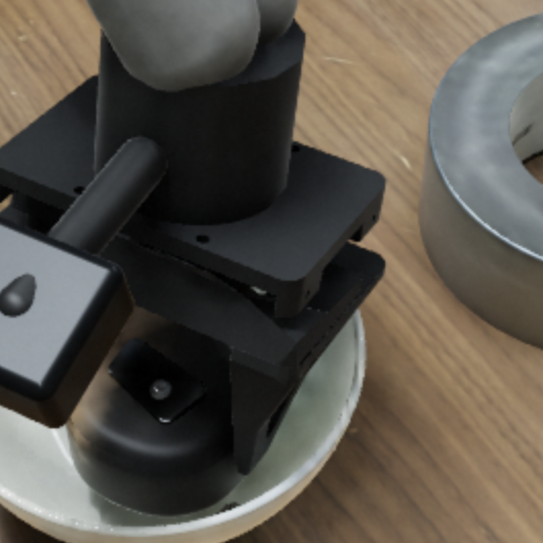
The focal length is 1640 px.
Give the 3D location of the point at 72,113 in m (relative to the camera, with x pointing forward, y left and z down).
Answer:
(0.500, 0.061, -0.048)

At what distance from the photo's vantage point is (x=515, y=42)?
646mm

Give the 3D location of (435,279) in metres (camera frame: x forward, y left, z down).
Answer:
(0.635, -0.063, 0.003)

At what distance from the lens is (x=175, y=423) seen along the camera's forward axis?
0.517 meters

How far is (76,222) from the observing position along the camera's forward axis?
424mm

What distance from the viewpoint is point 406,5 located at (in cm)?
73.2

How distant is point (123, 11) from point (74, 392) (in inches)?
3.85

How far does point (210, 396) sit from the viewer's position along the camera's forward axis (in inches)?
20.60

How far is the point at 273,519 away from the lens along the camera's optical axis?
567 mm

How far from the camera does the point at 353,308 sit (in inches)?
19.23

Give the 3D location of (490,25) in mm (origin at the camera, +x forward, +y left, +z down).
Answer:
(724, -94, -106)

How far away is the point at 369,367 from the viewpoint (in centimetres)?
60.8

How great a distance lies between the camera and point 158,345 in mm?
537
